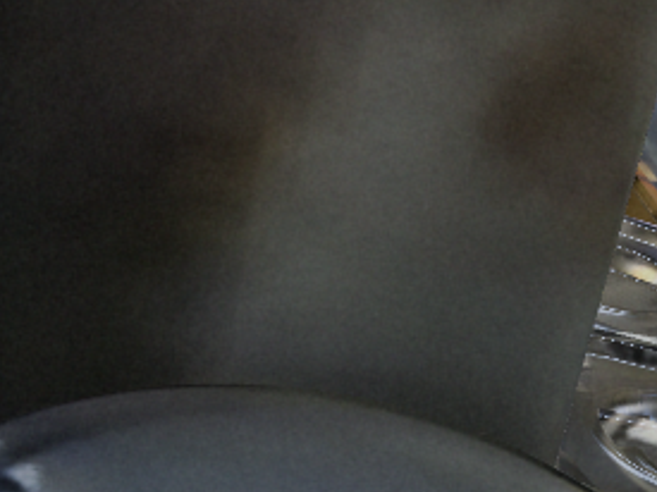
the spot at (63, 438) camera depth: 23.0 centimetres
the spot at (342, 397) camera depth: 26.2 centimetres
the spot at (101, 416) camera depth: 23.9 centimetres
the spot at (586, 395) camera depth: 49.9 centimetres
